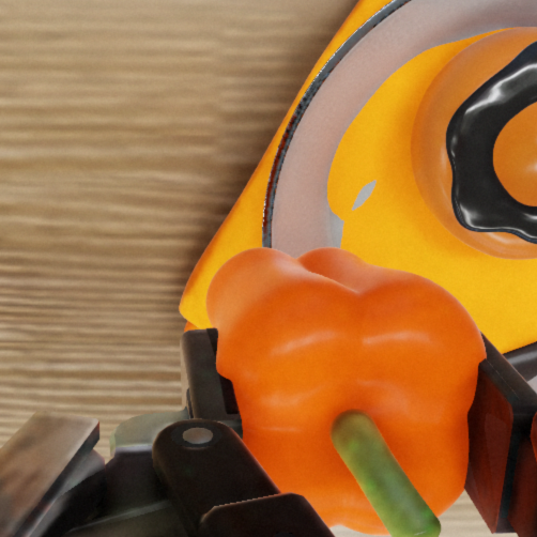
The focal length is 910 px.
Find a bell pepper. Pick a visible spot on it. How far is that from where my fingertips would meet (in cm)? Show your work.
Where the fingertips would meet: at (322, 365), depth ≈ 17.0 cm
Bell pepper: at (332, 371), depth ≈ 14.0 cm
Ahead = object depth − fingertip depth = 14.0 − 17.0 = -3.0 cm
Right of the fingertips ≈ -0.3 cm
Down from the fingertips ≈ -0.1 cm
Straight-line distance = √(ahead² + right² + down²) = √((-3.0)² + (-0.3)² + (-0.1)²) = 3.0 cm
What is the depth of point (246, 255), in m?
0.18
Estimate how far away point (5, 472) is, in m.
0.11
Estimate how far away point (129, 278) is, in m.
0.28
